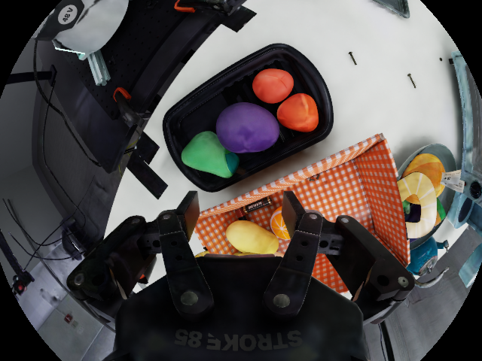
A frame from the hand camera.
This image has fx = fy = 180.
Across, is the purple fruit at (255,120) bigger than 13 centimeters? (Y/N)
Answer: N
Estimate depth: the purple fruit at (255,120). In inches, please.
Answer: 7.6 inches
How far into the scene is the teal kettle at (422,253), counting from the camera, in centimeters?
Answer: 23.0 centimeters
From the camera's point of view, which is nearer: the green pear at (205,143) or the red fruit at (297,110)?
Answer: the red fruit
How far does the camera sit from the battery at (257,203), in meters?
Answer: 0.278 meters
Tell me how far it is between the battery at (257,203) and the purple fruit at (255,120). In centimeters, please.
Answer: 13.6 centimeters
